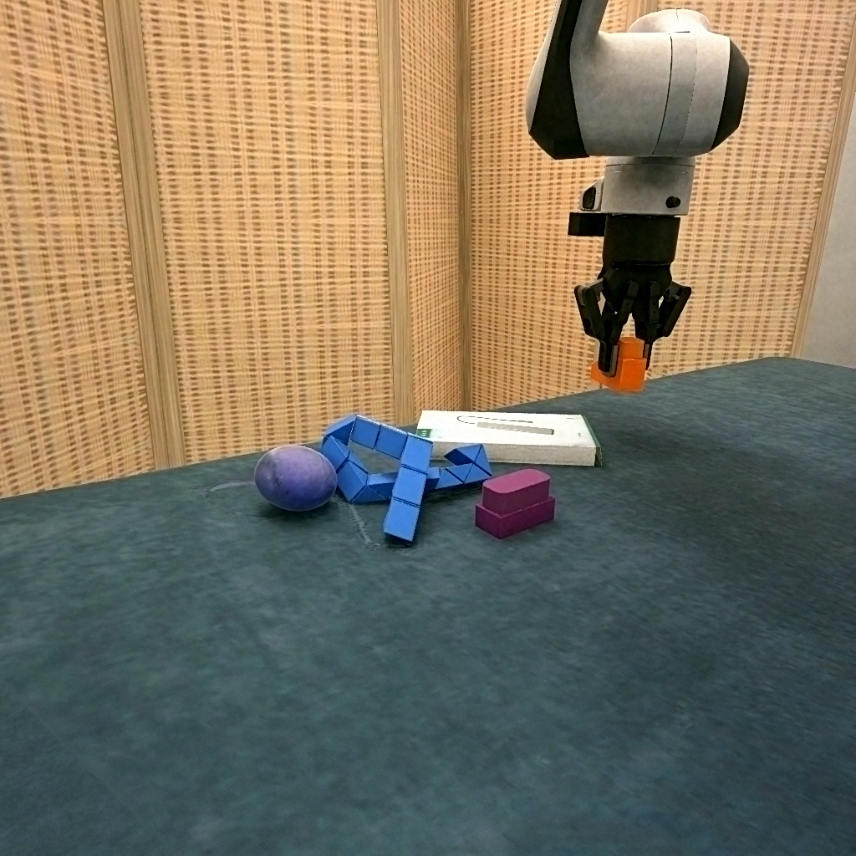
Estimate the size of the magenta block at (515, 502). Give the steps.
Real size ~ 6.5 cm
Edges: (475, 516), (549, 491)
Size in pixels = sqrt((549 - 475)**2 + (516 - 491)**2) = 78 px
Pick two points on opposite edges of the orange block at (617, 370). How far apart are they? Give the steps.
Real size ~ 6.1 cm
Edges: (615, 391), (622, 337)
Size in pixels = sqrt((622 - 615)**2 + (391 - 337)**2) = 54 px
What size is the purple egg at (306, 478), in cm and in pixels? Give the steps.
Real size ~ 7.0 cm
Edges: (254, 478), (336, 478)
Size in pixels = 336 - 254 = 82 px
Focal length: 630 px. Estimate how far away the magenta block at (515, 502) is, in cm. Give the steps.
Distance from the camera = focal length * real size / size in pixels = 630 * 6.5 / 78 = 52.5 cm
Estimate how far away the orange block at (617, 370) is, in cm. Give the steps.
Distance from the camera = focal length * real size / size in pixels = 630 * 6.1 / 54 = 71.2 cm
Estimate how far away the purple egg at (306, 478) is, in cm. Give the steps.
Distance from the camera = focal length * real size / size in pixels = 630 * 7.0 / 82 = 53.8 cm
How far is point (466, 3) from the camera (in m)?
1.55
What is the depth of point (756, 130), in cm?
137.6
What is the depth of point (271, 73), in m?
1.13
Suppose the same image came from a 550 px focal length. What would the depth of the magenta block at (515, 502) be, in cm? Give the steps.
Distance from the camera = focal length * real size / size in pixels = 550 * 6.5 / 78 = 45.8 cm
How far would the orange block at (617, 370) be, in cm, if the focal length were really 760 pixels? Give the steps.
Distance from the camera = focal length * real size / size in pixels = 760 * 6.1 / 54 = 85.9 cm
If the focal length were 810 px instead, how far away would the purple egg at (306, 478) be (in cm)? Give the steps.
Distance from the camera = focal length * real size / size in pixels = 810 * 7.0 / 82 = 69.1 cm
